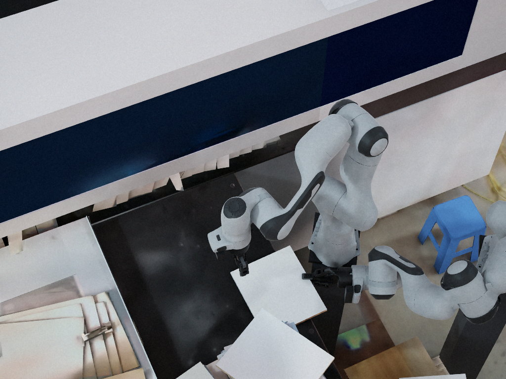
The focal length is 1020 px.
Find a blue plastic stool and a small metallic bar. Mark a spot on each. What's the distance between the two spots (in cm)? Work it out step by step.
Blue plastic stool: at (463, 217), depth: about 448.2 cm
Small metallic bar: at (97, 332), depth: about 334.5 cm
Difference in the image plane: about 147.0 cm
Depth difference = 448.2 - 334.5 = 113.7 cm
Total distance = sqrt(difference in the image plane^2 + depth difference^2) = sqrt(147.0^2 + 113.7^2) = 185.8 cm
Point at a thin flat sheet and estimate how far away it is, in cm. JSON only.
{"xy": [90, 314], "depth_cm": 339.6}
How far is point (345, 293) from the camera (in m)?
3.550
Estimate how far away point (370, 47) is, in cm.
356.4
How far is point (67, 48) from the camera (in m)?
3.229
